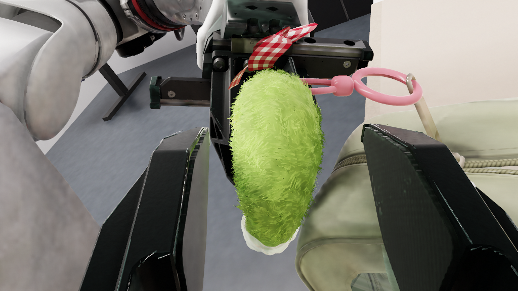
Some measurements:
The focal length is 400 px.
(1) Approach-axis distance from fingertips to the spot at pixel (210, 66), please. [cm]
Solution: 9.2 centimeters more.
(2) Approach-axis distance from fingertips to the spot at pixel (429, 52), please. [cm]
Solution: 35.4 centimeters more.
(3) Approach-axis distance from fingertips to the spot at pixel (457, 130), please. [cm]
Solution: 3.4 centimeters more.
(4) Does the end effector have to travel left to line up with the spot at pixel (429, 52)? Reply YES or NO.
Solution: NO
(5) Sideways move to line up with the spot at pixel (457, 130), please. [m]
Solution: About 0.070 meters to the right.
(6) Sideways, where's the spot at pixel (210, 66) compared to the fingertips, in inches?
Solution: 1.1 inches to the left to line up with the spot at pixel (210, 66).
